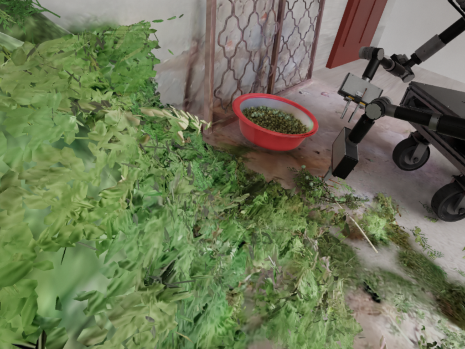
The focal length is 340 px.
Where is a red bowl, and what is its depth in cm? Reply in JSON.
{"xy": [267, 135], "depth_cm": 134.0}
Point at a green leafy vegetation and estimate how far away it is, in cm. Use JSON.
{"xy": [191, 274], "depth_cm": 65.3}
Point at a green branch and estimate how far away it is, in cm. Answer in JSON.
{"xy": [354, 199], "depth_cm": 123.8}
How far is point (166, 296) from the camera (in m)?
0.55
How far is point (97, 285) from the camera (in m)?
0.51
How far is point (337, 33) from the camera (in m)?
2.70
